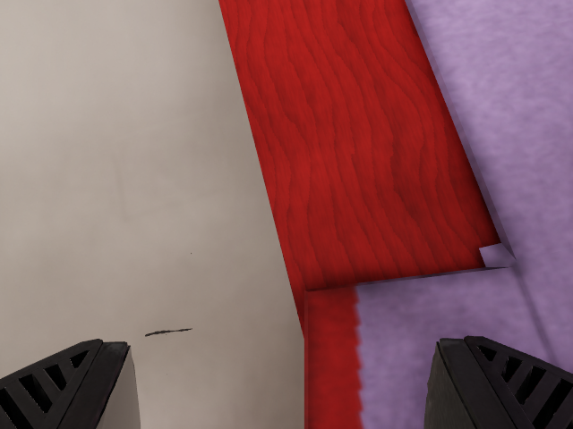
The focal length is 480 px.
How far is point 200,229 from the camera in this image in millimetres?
257

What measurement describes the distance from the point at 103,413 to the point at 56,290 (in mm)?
210

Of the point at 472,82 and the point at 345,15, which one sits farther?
the point at 345,15

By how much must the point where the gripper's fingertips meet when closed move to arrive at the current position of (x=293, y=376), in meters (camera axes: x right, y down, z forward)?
(0.004, 0.044, 0.137)

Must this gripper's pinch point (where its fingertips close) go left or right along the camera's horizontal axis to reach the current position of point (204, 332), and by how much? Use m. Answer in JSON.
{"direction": "left", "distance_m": 0.040}

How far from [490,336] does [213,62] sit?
0.775 ft

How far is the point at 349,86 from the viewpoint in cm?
15.3

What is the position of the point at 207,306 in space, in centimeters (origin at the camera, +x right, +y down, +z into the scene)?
(-4.0, 4.6, 24.2)

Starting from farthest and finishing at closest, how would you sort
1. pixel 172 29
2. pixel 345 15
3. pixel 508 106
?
pixel 172 29 > pixel 345 15 > pixel 508 106

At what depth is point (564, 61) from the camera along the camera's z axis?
0.141 m

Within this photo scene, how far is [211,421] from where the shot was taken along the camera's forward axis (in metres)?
0.222

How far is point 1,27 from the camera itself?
33.0cm

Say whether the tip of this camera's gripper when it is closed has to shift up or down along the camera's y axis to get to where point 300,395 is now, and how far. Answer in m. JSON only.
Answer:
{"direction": "down", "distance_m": 0.052}

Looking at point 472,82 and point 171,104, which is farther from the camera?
point 171,104

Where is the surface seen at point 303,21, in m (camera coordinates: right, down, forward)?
(0.006, -0.066, 0.165)

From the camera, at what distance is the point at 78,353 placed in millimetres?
79

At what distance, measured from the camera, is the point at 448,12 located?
0.501 ft

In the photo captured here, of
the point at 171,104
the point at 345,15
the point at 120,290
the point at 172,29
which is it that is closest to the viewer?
the point at 345,15

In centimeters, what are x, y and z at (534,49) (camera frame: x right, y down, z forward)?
(7.4, -4.9, 14.4)

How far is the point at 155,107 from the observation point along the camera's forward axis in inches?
11.38

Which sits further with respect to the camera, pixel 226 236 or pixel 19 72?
pixel 19 72

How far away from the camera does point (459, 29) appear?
0.150 meters

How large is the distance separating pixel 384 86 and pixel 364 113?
1.2cm

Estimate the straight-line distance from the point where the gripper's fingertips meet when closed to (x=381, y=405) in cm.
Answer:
3.9

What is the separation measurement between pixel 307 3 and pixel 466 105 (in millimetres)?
67

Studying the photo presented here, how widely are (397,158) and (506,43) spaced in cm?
4.9

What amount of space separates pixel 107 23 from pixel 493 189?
28.3 cm
